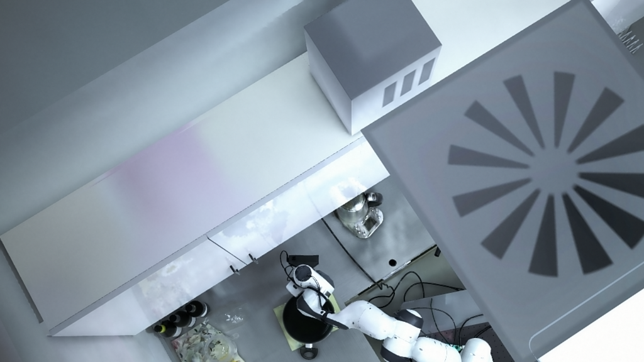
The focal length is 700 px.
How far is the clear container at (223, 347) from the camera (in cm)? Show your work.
Actual span: about 15.8 cm
Edges: (202, 347), (237, 347)
Apparent span = 237 - 202 = 35 px
Distance from the camera = focal length * actual span / apparent span = 700 * 15.8 / 35 = 316.0 cm
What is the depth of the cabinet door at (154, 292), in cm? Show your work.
Actual span: about 52.3 cm
Edges: (81, 335), (227, 251)
Apparent span = sqrt((227 - 81)^2 + (335 - 251)^2) = 168 px
Distance from the camera = focal length * actual span / apparent span = 700 * 52.3 / 168 = 217.9 cm
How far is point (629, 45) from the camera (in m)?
3.333
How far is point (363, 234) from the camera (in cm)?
328.3
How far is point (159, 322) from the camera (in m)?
3.248
